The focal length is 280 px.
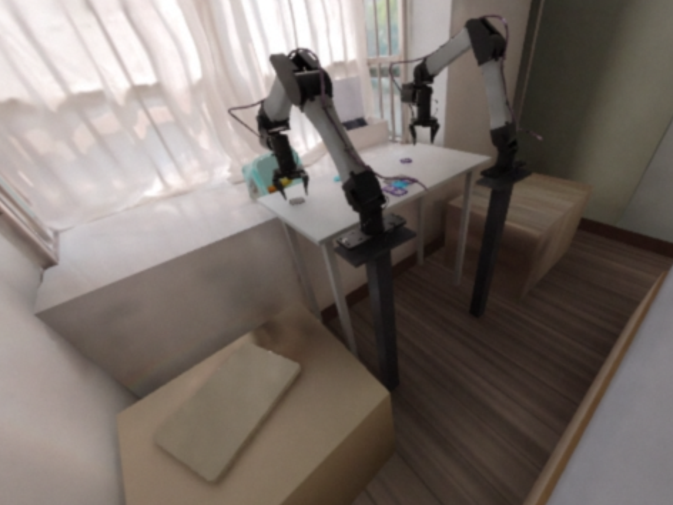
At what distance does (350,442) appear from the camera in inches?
26.57

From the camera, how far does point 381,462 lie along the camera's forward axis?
2.910 ft

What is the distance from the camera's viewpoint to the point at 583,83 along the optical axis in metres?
1.532

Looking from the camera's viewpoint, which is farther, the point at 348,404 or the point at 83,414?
the point at 83,414

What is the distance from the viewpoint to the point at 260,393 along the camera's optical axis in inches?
30.98

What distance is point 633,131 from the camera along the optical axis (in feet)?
4.579

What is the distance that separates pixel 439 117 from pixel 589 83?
980 mm

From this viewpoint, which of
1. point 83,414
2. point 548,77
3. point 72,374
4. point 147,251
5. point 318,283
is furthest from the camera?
point 548,77

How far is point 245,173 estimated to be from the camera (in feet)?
4.241

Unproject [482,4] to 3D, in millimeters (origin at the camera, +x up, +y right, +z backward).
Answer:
(1178, 737, -1346)

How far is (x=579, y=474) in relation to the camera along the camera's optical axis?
429 millimetres

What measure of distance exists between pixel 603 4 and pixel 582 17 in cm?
9.8

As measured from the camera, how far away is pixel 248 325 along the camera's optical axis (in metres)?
1.284

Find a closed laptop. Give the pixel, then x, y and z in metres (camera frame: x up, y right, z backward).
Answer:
(260, 377), at (-0.375, -0.202, -0.830)

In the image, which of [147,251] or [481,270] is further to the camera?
[481,270]

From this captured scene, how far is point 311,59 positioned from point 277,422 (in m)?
0.904

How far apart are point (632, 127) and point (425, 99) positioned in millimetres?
1413

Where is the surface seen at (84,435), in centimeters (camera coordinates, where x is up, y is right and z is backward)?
(-45.0, -57.8, -74.5)
